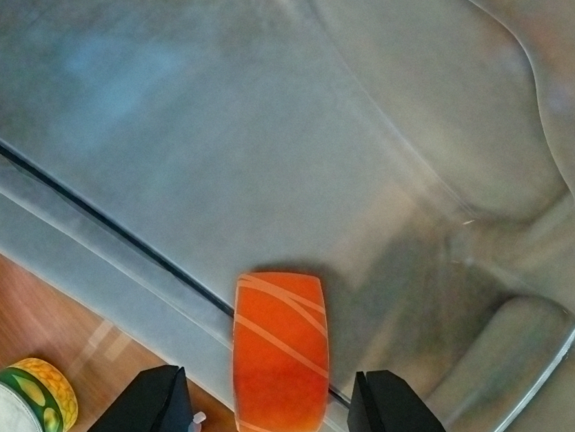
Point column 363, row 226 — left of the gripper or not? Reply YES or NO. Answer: NO
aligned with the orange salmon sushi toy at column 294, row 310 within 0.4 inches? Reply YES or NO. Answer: NO
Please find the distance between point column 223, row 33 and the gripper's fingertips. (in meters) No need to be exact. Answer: 0.11 meters
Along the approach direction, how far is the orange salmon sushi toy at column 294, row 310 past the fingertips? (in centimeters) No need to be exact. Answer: 1 centimeter
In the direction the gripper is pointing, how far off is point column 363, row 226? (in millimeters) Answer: 40 millimeters
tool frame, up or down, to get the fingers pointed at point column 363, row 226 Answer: up
